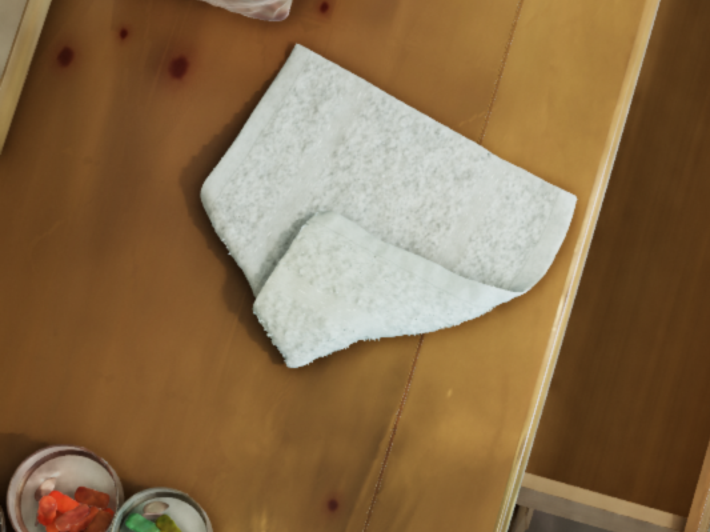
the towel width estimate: 0.2 m.
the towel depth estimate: 2.1 m.
